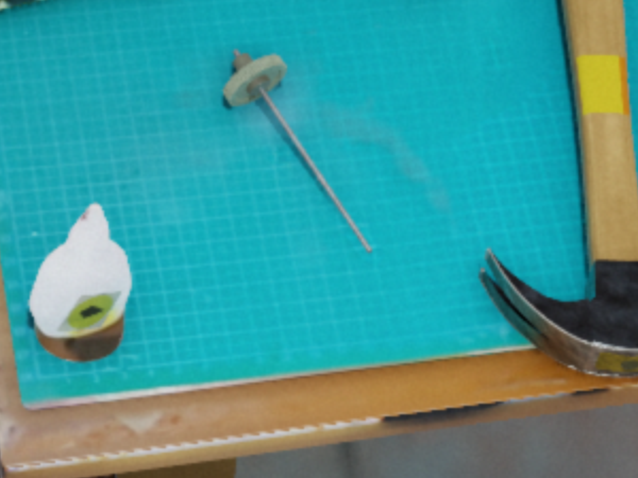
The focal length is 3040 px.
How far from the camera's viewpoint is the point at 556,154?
118.2 cm

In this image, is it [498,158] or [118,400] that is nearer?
[118,400]

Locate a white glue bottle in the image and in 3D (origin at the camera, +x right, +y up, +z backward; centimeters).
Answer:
[64, 311], at (-9.1, -2.6, -109.3)

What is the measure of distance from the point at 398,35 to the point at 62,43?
0.133 m

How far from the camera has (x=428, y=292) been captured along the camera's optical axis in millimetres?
1141

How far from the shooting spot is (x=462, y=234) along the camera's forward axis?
1157 millimetres

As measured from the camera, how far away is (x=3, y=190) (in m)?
1.148

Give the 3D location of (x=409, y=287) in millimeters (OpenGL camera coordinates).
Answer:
(34, -18, -1141)

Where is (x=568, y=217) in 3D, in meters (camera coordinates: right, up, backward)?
(0.096, 0.008, -1.166)

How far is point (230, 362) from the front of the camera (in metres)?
1.116

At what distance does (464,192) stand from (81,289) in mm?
169

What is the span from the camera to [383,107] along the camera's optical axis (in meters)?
1.186

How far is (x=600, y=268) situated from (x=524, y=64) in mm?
113

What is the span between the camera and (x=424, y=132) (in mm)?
1181

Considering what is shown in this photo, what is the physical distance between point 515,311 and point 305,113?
0.121 meters

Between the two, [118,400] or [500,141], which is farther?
[500,141]

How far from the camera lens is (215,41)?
1196 millimetres
